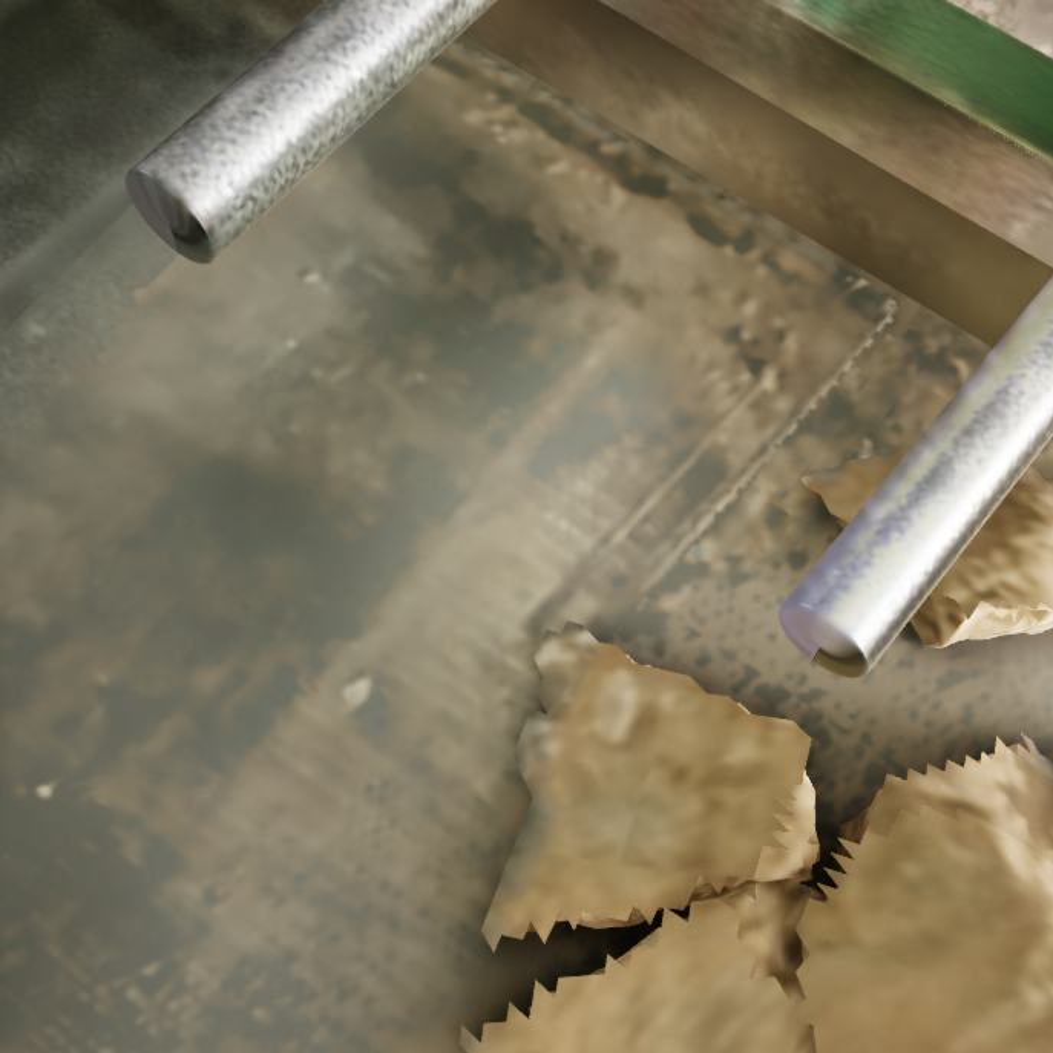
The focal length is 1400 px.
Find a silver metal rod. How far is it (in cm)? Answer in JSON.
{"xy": [980, 433], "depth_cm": 26.3}
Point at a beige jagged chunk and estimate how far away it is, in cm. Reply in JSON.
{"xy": [915, 975], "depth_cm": 27.3}
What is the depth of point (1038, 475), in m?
0.361
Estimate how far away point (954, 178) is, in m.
0.332
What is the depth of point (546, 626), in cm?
34.1
